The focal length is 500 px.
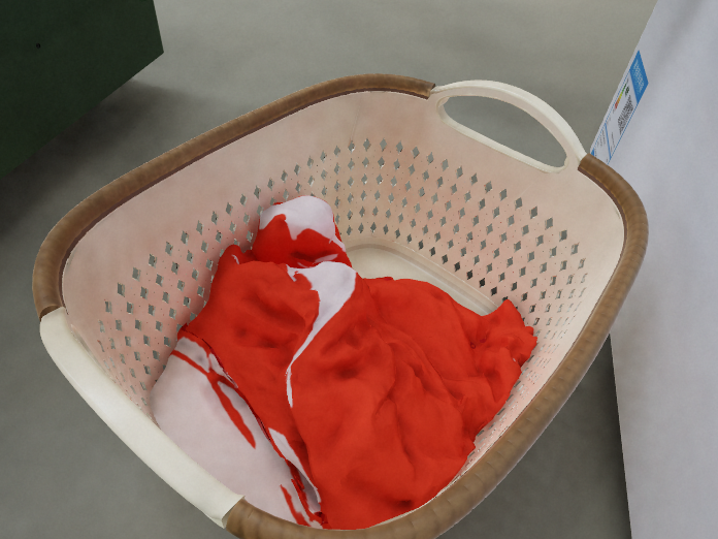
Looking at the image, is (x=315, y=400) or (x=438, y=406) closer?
(x=315, y=400)

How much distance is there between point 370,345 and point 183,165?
0.148 metres

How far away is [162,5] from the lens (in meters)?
0.794

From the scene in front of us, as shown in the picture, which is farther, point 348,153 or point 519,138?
point 519,138

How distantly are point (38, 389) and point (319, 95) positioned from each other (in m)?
0.279

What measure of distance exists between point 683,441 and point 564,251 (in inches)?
5.28

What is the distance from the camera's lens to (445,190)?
1.296 feet

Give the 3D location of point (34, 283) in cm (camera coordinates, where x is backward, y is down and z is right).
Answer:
(-21.1, 0.6, -13.7)

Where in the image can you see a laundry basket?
(254,158)

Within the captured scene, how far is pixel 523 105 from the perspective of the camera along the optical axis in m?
0.326

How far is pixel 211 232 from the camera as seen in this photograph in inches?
12.98

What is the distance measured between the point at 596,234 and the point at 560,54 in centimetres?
58.7

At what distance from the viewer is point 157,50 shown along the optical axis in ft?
1.871

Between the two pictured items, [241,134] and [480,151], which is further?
[480,151]

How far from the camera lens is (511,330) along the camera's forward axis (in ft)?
1.207

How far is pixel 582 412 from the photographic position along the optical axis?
0.365 m

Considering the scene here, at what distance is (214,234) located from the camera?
1.090 feet

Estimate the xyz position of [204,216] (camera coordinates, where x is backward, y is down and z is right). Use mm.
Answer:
(-317, -34, -98)
